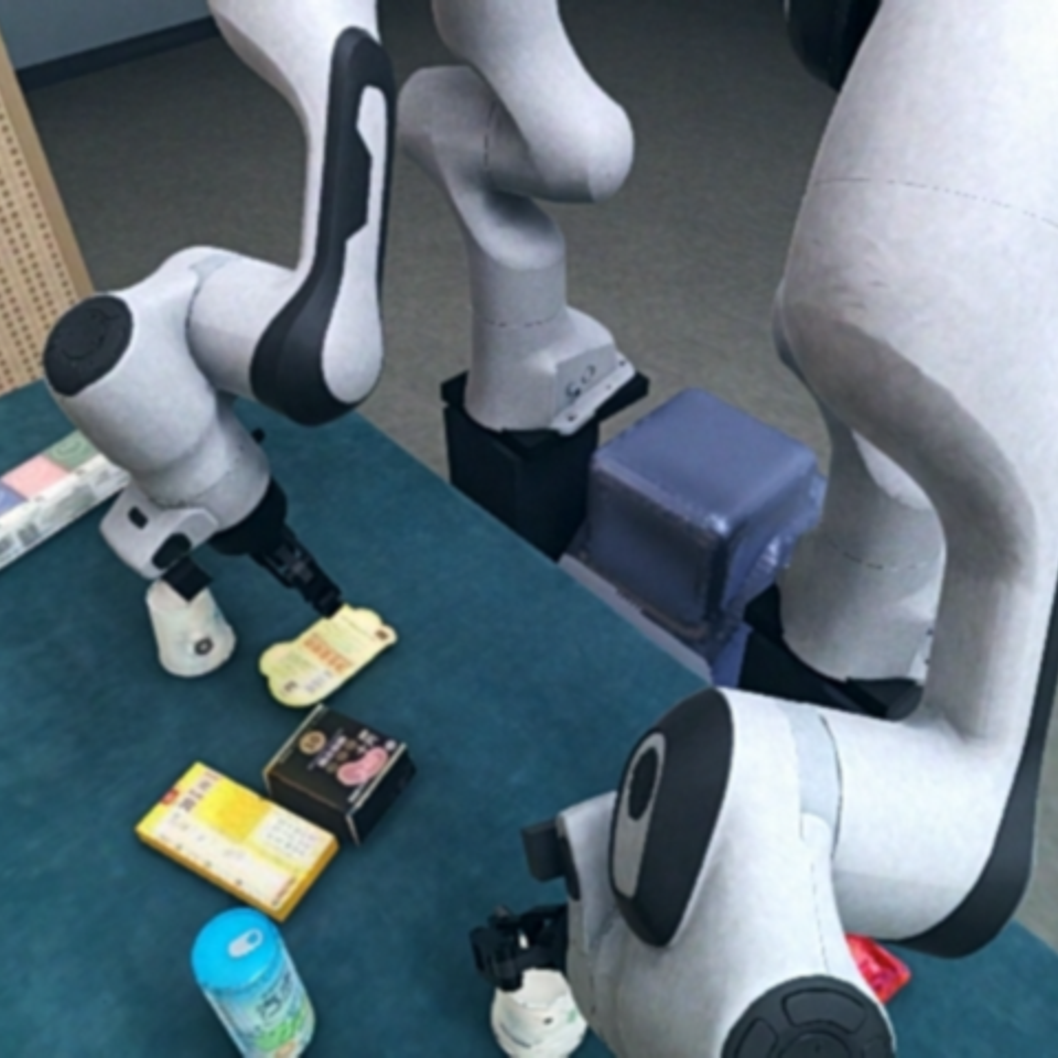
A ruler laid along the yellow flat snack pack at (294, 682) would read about 12.0 cm.
